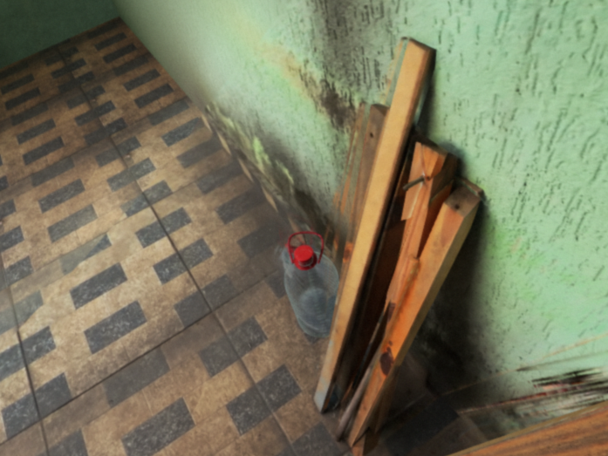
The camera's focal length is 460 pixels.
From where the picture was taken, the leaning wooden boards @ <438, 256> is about 69 cm away.
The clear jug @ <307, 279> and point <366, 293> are 26 cm apart.
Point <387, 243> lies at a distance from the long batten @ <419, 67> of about 31 cm.
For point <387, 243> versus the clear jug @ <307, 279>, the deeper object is the clear jug @ <307, 279>.
